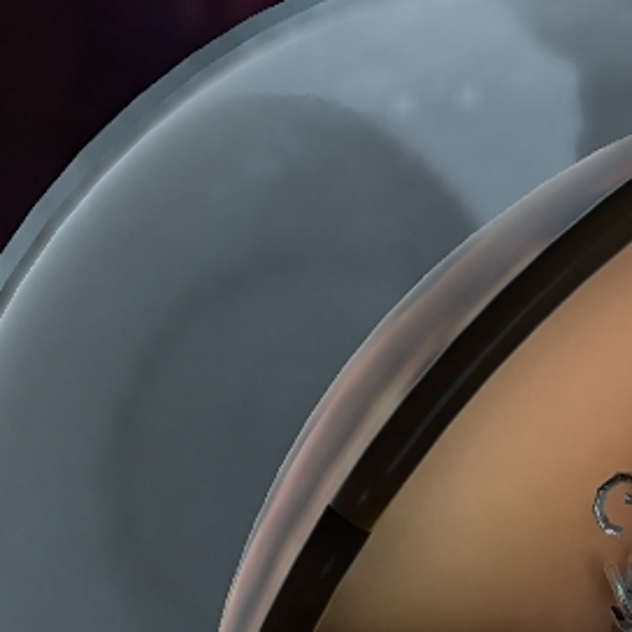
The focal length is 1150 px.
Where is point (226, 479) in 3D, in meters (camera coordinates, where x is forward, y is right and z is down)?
(0.176, -0.014, 0.025)

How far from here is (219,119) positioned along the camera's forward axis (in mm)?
137

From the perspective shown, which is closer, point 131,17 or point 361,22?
point 361,22

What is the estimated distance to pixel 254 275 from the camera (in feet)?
0.56

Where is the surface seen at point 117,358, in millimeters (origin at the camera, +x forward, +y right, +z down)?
(160, -28, 6)

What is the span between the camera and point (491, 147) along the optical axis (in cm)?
16.6

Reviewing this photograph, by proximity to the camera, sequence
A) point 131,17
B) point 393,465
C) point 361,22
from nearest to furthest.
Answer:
point 393,465 → point 361,22 → point 131,17

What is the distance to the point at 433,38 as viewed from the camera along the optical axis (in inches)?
5.45

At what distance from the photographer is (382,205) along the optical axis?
17.3cm

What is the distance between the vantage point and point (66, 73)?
0.535 feet

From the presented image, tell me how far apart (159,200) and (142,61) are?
3.2cm

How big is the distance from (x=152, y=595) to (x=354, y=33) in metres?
0.09

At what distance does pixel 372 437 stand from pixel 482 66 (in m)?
0.09

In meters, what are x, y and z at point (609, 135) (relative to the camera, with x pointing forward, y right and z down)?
(0.161, 0.040, -0.024)

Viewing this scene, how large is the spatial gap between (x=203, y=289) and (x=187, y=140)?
0.04 meters

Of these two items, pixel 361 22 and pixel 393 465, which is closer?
pixel 393 465

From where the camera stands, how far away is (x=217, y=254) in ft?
0.54

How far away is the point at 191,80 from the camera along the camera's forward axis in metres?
0.11

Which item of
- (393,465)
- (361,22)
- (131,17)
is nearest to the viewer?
(393,465)

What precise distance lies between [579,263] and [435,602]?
0.108 feet

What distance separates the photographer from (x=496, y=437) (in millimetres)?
86

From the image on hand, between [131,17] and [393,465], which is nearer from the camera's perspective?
[393,465]
